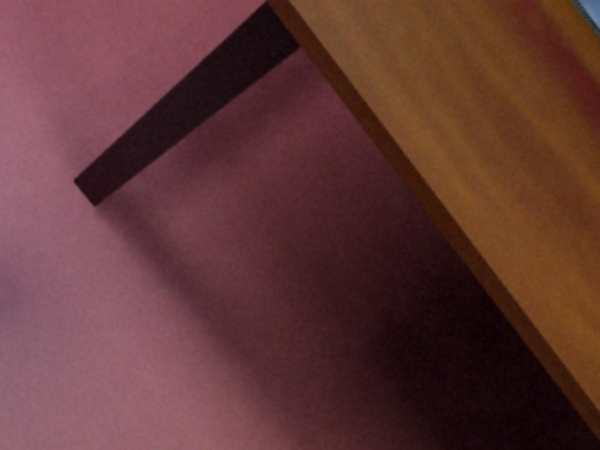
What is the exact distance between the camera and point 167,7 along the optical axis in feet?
5.094

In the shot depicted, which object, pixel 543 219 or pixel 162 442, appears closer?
pixel 543 219

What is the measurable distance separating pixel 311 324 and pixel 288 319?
1.22 inches

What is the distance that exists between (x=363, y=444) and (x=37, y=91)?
569 mm

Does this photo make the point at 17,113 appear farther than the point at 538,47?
Yes

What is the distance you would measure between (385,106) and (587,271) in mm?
177

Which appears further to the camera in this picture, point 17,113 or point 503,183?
point 17,113

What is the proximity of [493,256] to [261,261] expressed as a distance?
73.8 cm

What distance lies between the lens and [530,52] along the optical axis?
86.3 centimetres

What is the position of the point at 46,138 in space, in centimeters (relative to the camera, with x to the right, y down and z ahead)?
(-28.9, -9.9, 147.3)

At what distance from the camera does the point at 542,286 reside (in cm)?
83.7

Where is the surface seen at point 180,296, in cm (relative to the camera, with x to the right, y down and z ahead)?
(-13.9, 8.3, 150.2)

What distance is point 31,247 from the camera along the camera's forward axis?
1447mm

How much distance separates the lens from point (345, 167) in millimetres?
1606

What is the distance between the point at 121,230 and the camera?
1.489m

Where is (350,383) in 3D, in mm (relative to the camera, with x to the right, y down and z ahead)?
(61, 193, 1562)

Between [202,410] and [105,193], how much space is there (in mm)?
279

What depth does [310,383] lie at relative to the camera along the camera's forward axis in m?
1.543

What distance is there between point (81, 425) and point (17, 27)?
45.9cm

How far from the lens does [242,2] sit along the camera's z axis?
62.61 inches

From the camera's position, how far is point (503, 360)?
1.645m
